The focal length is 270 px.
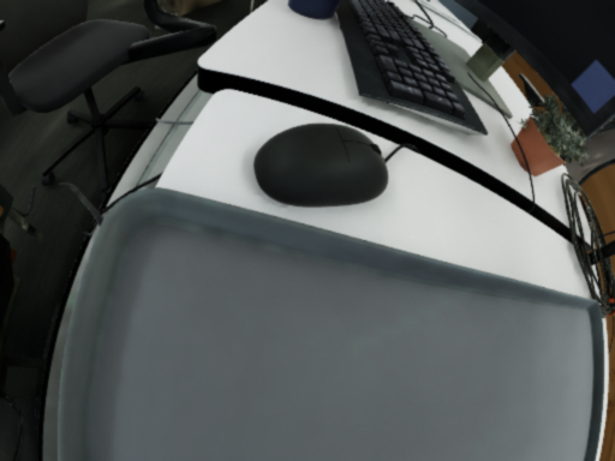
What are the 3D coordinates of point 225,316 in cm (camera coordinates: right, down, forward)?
(-4.4, 4.6, 13.4)

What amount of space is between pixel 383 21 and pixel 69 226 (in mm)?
1164

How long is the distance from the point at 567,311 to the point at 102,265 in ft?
1.59

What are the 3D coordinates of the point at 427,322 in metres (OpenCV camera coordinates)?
(0.083, 0.064, 0.166)

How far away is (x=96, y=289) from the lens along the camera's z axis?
0.352 feet

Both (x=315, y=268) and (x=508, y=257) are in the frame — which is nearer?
(x=315, y=268)

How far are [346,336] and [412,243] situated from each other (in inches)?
3.58

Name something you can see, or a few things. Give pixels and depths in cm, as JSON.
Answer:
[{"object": "chair", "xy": [90, 48], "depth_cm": 51.1}, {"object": "black computer mouse", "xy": [321, 150], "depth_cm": 15.9}, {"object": "black keyboard", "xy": [375, 57], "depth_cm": 26.8}, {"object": "coiled black cable", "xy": [608, 274], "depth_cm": 30.2}]

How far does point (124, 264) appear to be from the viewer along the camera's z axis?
0.420 feet

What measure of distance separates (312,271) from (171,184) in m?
0.11

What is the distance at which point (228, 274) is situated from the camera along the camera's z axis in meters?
0.14

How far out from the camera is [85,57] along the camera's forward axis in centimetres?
49.3

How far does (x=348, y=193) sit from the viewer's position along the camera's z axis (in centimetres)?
17.3

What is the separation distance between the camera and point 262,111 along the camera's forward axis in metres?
0.21

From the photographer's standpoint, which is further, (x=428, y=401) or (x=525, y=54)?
(x=525, y=54)

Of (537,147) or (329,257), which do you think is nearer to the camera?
(329,257)

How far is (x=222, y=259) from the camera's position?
0.15 meters

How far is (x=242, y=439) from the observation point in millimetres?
107
